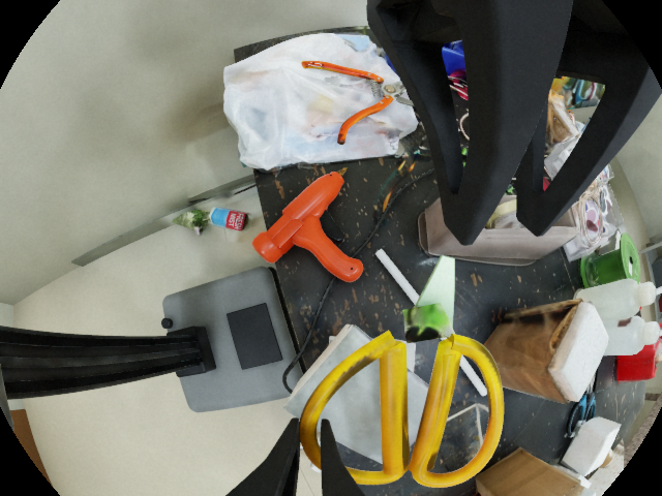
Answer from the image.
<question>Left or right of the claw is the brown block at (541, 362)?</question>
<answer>Right.</answer>
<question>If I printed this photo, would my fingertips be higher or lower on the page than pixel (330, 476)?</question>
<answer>Higher.</answer>
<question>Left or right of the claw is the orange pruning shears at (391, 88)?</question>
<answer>Right.</answer>
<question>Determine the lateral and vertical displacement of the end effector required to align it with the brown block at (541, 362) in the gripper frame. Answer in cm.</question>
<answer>Right: 19.9cm, down: 3.1cm.</answer>
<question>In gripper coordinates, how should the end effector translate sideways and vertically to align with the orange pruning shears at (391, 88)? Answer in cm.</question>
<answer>Right: 10.8cm, up: 26.7cm.</answer>
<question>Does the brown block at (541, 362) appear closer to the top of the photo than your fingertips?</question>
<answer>Yes.</answer>
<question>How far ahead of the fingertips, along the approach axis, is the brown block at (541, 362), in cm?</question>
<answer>~4.7cm.</answer>
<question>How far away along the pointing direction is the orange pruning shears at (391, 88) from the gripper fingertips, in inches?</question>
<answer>~13.0in.</answer>
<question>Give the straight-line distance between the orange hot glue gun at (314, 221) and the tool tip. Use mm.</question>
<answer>~223mm.</answer>
